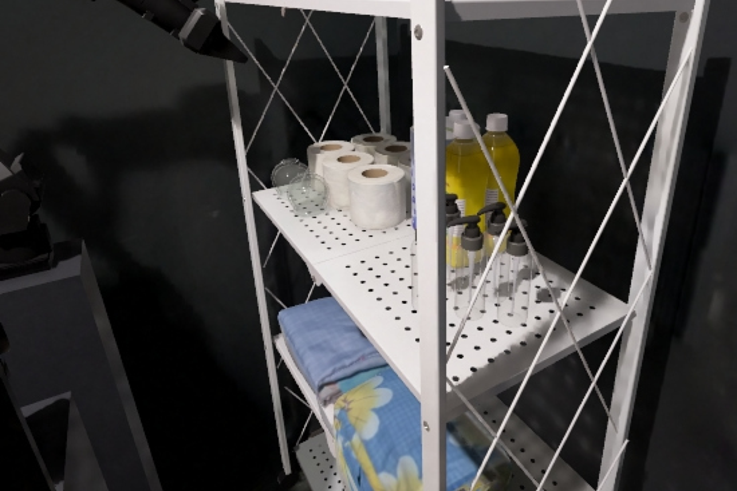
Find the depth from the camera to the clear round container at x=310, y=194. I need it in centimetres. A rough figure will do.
The depth is 89 cm.

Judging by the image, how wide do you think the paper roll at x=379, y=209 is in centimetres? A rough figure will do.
It measures about 10 cm.

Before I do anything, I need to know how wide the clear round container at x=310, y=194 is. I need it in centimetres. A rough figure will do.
Somewhere near 8 cm.

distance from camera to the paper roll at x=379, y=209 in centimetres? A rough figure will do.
85 cm from the camera.

